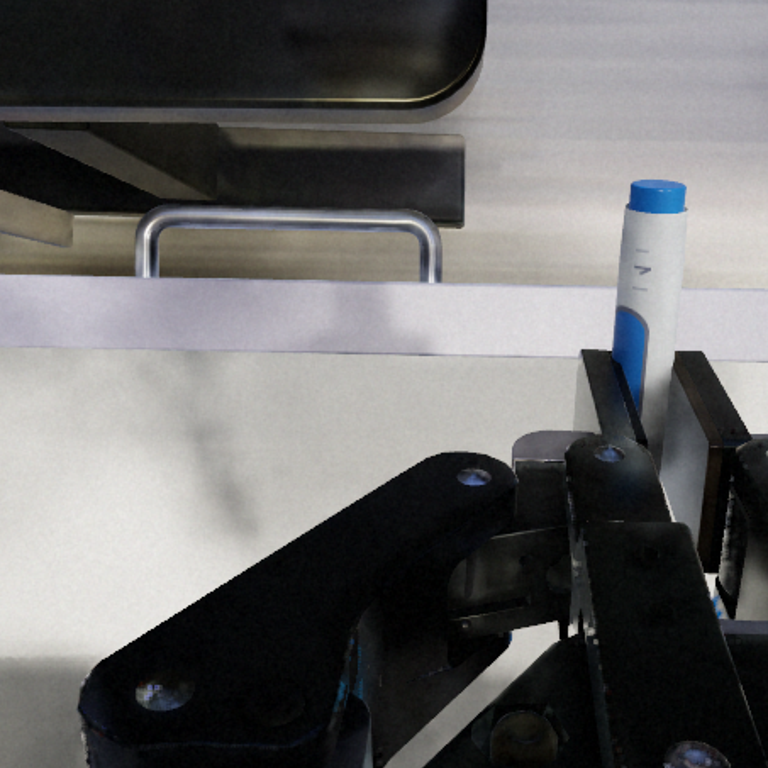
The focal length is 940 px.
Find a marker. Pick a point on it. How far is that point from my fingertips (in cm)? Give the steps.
Where the fingertips would meet: pixel (632, 402), depth ≈ 16.9 cm
Marker: pixel (648, 351), depth ≈ 15.4 cm
Forward = object depth - fingertip depth = 15.4 - 16.9 = -1.5 cm
Right of the fingertips ≈ 0.0 cm
Down from the fingertips ≈ -0.9 cm
Total distance = √(forward² + right² + down²) = √((-1.5)² + 0.0² + (-0.9)²) = 1.7 cm
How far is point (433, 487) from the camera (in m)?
0.115
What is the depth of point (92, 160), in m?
0.738
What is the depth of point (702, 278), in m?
1.027
